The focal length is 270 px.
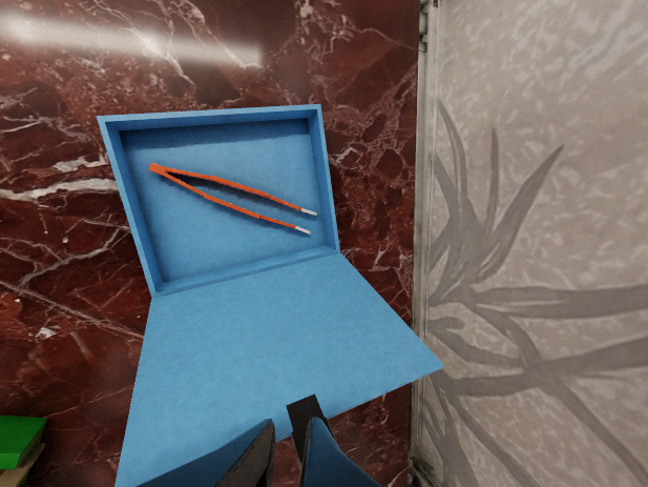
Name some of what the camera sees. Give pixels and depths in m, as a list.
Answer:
- tweezers (157,170): 0.214 m

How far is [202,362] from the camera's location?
163 millimetres

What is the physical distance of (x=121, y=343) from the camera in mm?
242

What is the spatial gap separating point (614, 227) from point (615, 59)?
0.13 m

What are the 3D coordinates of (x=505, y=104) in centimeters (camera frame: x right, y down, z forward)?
(19.1, -14.6, 29.3)

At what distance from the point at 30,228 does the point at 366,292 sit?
0.26 m

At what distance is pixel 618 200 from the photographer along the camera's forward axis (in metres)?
0.22

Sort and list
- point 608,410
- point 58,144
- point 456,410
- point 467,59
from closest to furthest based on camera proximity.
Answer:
point 58,144 → point 608,410 → point 467,59 → point 456,410

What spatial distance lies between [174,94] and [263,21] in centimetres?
10.2

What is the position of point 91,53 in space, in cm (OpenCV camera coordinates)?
(-17.5, -14.3, 20.5)

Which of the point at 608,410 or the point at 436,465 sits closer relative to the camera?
the point at 608,410

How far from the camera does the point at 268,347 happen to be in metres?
0.17

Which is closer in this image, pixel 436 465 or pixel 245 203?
pixel 245 203

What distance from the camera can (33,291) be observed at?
0.21 meters

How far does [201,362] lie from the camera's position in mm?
163

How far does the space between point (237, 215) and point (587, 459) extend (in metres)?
0.39

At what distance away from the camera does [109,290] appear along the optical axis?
0.23m

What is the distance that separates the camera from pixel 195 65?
231 millimetres
